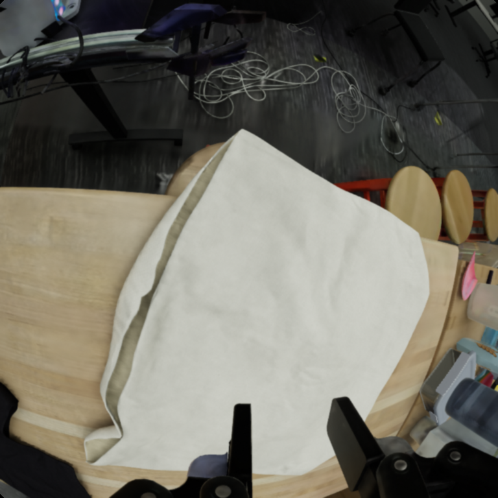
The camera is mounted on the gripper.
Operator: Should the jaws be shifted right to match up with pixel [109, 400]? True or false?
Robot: False.
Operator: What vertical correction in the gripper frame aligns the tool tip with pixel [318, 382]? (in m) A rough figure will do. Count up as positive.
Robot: -0.08
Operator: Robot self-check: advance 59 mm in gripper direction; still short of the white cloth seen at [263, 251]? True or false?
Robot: True.
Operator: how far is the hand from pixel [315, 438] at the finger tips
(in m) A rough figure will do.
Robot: 0.27
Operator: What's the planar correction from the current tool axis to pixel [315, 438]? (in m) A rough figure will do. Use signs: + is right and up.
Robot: (0.08, -0.20)
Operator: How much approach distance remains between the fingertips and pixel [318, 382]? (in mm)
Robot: 134
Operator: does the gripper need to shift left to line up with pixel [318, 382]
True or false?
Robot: False.
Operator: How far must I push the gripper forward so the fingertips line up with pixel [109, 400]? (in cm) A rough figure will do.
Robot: 9
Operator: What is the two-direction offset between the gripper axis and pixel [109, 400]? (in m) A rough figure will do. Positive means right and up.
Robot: (-0.15, -0.08)
